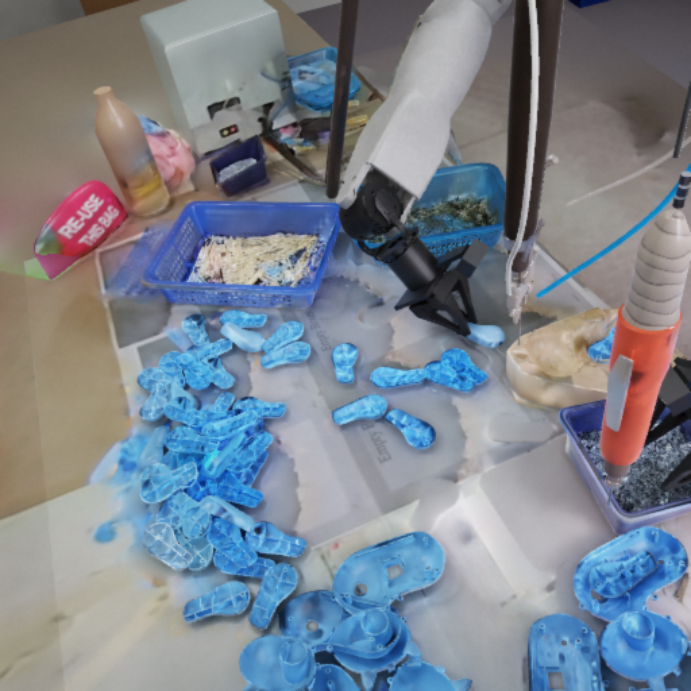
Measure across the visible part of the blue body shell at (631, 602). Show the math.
Real size ≈ 14.5 cm
Edge pixels: (629, 531), (634, 681)
Apparent size = sqrt((634 - 629)^2 + (681 - 531)^2) = 150 px
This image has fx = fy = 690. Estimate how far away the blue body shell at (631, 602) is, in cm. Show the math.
Depth = focal length * real size / apparent size = 690 * 14.5 / 150 = 66.7 cm
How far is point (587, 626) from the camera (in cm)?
65.2
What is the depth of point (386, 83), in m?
2.074
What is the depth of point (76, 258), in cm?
123.4
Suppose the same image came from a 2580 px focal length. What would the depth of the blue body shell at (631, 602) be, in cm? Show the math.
Depth = focal length * real size / apparent size = 2580 * 14.5 / 150 = 249.4 cm
